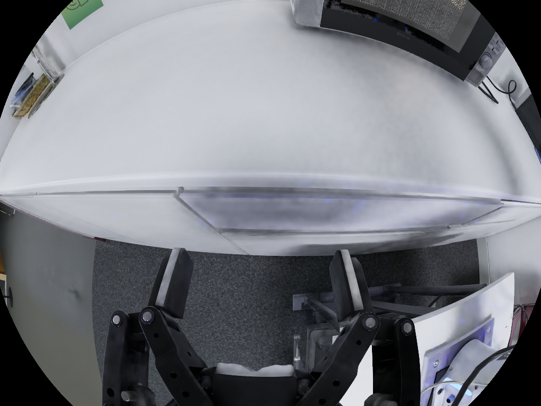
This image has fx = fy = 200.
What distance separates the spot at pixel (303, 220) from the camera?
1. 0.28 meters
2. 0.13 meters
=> 1.
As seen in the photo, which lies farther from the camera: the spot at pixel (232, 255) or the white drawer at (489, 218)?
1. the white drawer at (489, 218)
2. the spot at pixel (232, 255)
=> 2.
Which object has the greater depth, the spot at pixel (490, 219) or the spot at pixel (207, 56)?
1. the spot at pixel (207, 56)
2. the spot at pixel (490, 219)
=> 2.
